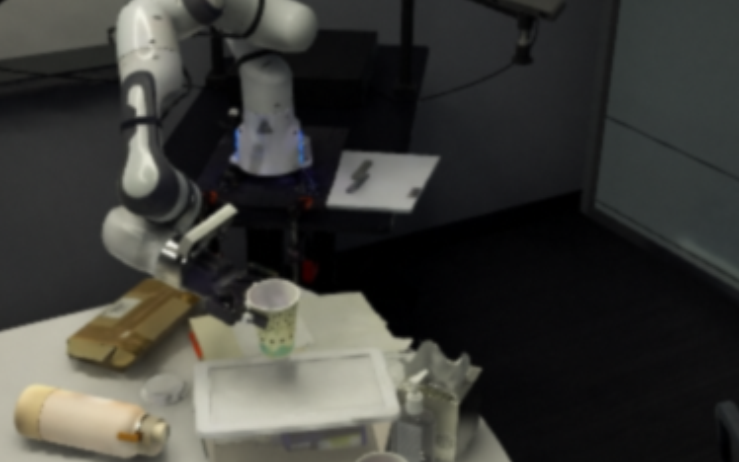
Operator: If you stretched a string from the clear plastic container at (255, 449) straight to pixel (4, 447), how long would it be?
[1] 0.98 m
[2] 0.45 m
Robot: [2] 0.45 m
Operator: Need to know if the paper cup at (269, 303) is further from the camera than the brown cardboard box at (135, 316).
[1] No
[2] Yes
Robot: [1] No
Operator: What depth would a depth sensor at the camera report for the clear plastic container at (255, 449)?
[1] 3.63 m
[2] 0.90 m
[3] 1.81 m
[4] 0.45 m
Robot: [3] 1.81 m
